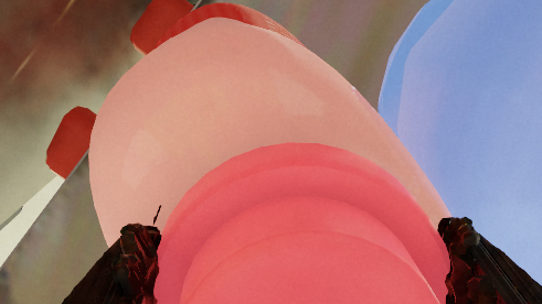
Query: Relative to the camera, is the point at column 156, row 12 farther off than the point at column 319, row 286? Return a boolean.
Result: true
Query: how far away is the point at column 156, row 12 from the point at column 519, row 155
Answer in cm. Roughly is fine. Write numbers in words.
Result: twenty-two centimetres
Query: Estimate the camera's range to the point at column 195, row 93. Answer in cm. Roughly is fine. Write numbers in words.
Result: twelve centimetres
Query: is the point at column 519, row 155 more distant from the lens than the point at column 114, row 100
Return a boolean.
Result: true
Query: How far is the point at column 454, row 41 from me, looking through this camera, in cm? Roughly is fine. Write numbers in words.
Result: nineteen centimetres
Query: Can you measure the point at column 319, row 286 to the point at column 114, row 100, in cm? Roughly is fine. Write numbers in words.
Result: five centimetres
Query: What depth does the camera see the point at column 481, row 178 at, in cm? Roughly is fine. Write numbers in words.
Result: seventeen centimetres
